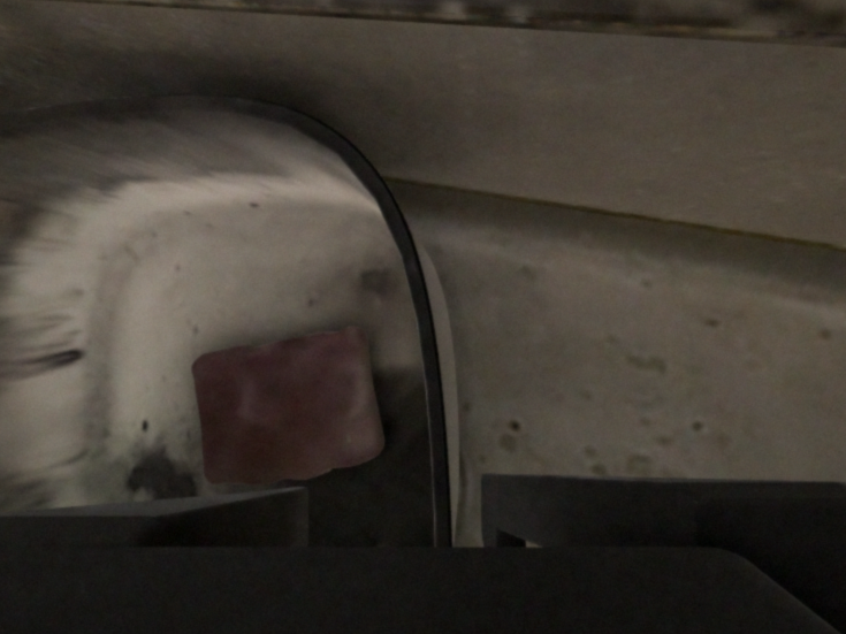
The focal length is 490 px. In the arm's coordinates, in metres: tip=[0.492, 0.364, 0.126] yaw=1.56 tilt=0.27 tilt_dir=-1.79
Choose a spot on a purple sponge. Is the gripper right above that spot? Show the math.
Purple sponge: pixel (279, 422)
Going straight down, the gripper lands at: (453, 409)
Error right in the image ≈ -0.086 m
Error up in the image ≈ -0.012 m
Image right, in the arm's axes = (cos(yaw), sin(yaw)) = (cos(1.56), sin(1.56)) = (0.011, 1.000)
Image up, in the arm's axes = (-sin(yaw), cos(yaw)) = (-1.000, 0.011)
Move = error right × image right + error up × image up = -0.086 × (0.011, 1.000) + (-0.012) × (-1.000, 0.011) = (0.011, -0.086) m
Goal = tip + move = (0.492, 0.364) + (0.011, -0.086) = (0.503, 0.278) m
Length of the move = √(0.011² + (-0.086)²) = 0.087 m
Lined up (within 0.02 m)? 0.087 ≥ 0.02, so no
